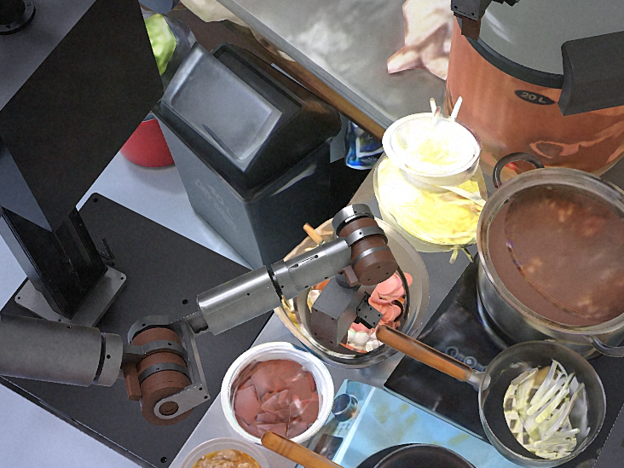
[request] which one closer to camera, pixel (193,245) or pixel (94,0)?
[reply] Pixel (94,0).
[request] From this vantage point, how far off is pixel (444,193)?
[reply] 172cm.
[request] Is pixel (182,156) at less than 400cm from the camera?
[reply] Yes.
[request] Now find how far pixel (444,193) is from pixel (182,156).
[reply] 93cm.
